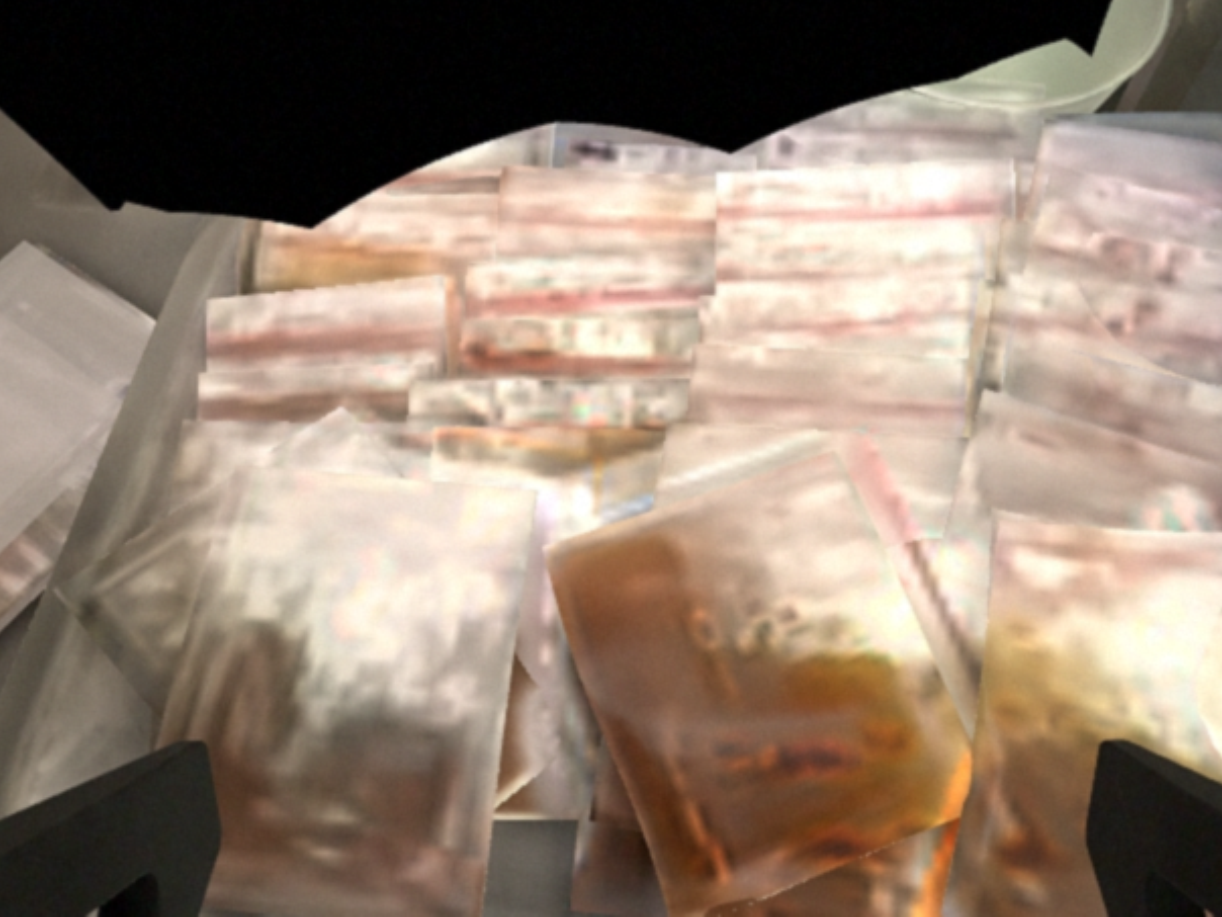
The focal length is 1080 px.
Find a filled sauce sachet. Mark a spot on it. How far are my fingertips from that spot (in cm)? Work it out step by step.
Where the fingertips would meet: pixel (653, 787), depth ≈ 12.2 cm
Filled sauce sachet: pixel (765, 758), depth ≈ 23.7 cm
Ahead = object depth - fingertip depth = 23.7 - 12.2 = 11.5 cm
Right of the fingertips ≈ 2.3 cm
Down from the fingertips ≈ 3.1 cm
Straight-line distance = √(ahead² + right² + down²) = √(11.5² + 2.3² + 3.1²) = 12.1 cm
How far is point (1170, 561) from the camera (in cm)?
23.8
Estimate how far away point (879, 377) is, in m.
0.283
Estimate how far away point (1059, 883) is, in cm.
22.3
